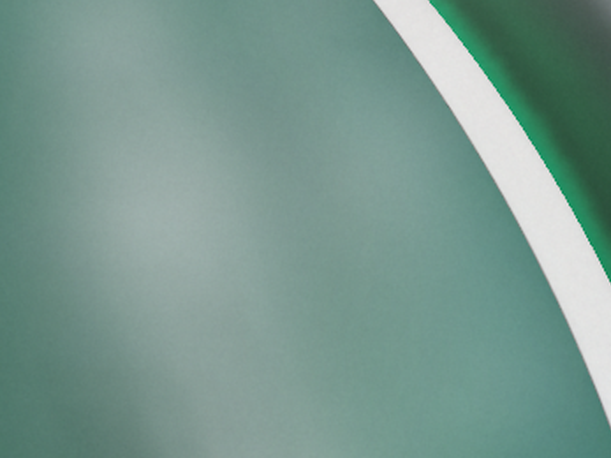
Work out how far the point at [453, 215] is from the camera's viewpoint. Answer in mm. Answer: 257 mm
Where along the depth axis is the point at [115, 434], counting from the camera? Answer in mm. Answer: 178 mm
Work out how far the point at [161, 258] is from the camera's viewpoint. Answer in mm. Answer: 216 mm
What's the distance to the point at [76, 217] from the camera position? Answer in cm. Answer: 21.7 cm
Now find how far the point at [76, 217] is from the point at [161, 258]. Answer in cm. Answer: 4.1 cm
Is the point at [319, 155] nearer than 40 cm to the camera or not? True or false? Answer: true
